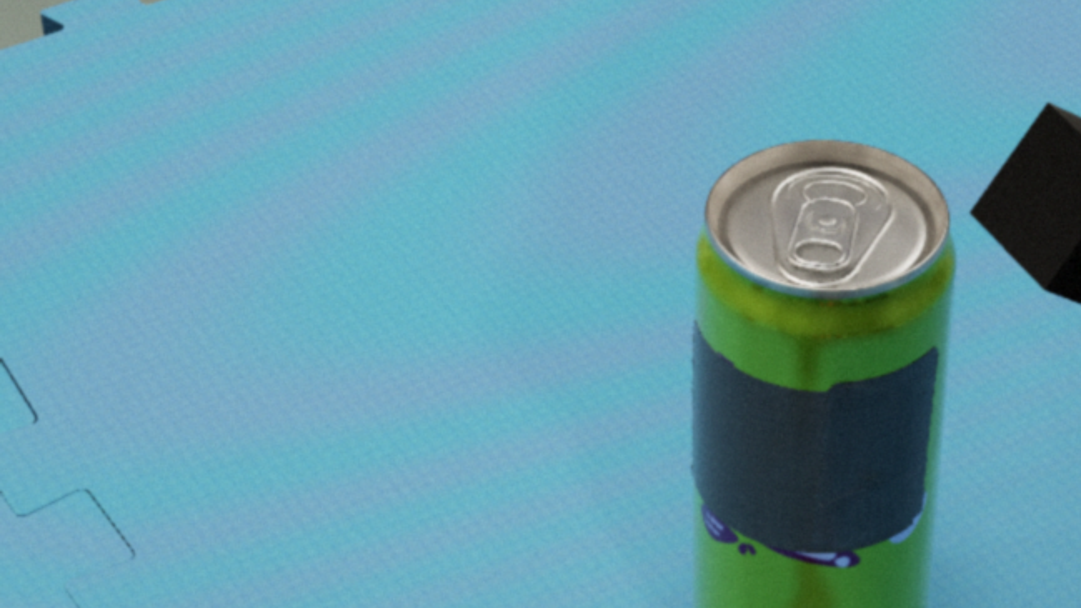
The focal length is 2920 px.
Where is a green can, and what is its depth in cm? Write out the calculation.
Pixel: (836, 580)
Opposite edges: (693, 436), (942, 443)
Size in pixels = √((942 - 693)² + (443 - 436)²) = 249 px
True size ≈ 5.7 cm
Distance from the camera = focal length · true size / size in pixels = 2920 · 5.7 / 249 = 66.8 cm
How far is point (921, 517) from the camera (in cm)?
67.6
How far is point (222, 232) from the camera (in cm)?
85.5
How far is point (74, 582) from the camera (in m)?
0.744
